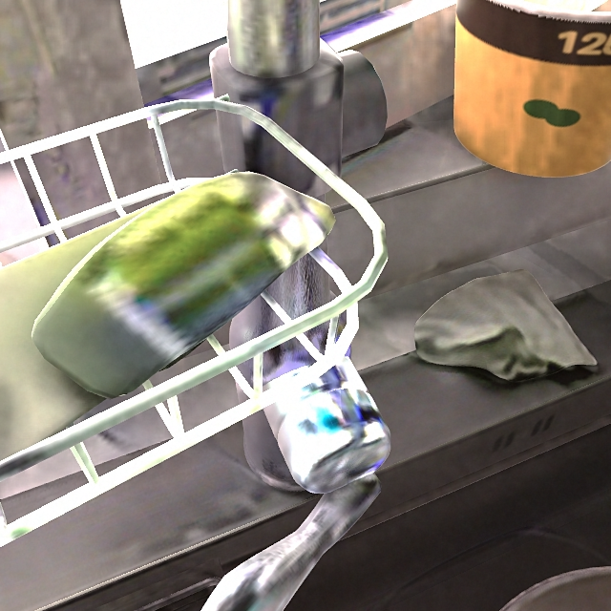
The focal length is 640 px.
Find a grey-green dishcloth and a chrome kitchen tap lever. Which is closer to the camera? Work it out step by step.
Grey-green dishcloth: at (462, 330), depth ≈ 39.4 cm
Chrome kitchen tap lever: at (288, 569), depth ≈ 23.1 cm
Compare the depths: 23.1 < 39.4
Answer: chrome kitchen tap lever
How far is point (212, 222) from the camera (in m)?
0.163
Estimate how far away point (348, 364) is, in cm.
28.0
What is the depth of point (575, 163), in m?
0.381
